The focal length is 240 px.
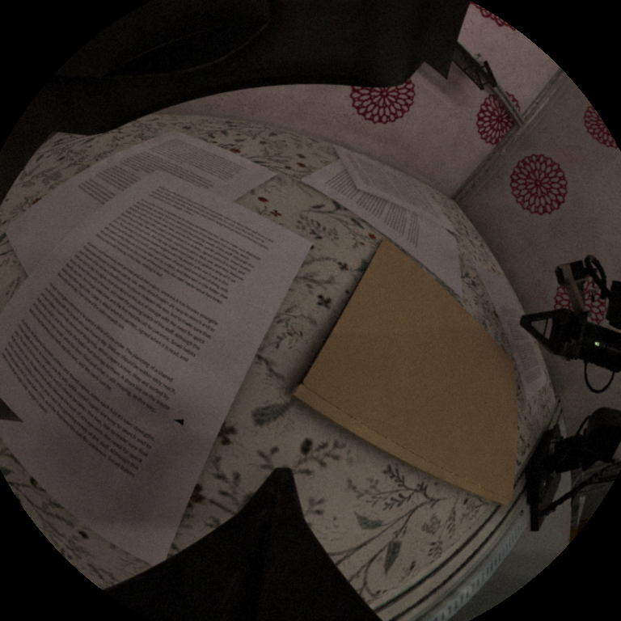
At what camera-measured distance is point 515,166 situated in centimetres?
47.0

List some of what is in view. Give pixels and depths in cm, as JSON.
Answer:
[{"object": "beige folder", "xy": [453, 420], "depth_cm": 18.0}, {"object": "white printed paper", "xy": [373, 181], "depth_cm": 40.0}]

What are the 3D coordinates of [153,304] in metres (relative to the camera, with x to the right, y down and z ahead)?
(-0.110, -0.004, 0.143)

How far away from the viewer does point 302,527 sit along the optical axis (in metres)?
0.039

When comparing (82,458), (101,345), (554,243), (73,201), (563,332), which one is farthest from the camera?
(554,243)

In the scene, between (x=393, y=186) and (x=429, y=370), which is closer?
(x=429, y=370)

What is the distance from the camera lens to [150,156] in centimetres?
21.9

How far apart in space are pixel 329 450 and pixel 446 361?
0.505 feet

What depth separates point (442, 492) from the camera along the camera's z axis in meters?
0.152

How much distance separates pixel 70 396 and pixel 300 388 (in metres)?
0.153

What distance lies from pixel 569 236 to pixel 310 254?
73.5 cm

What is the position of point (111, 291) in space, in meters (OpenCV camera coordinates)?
(-0.144, -0.014, 0.132)

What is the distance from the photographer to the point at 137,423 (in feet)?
0.342

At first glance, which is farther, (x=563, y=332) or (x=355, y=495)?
(x=563, y=332)

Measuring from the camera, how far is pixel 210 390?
0.134 metres

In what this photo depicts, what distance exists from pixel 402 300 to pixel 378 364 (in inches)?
3.50

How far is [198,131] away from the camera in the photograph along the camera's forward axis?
29.3 cm

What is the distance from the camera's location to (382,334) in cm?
19.8
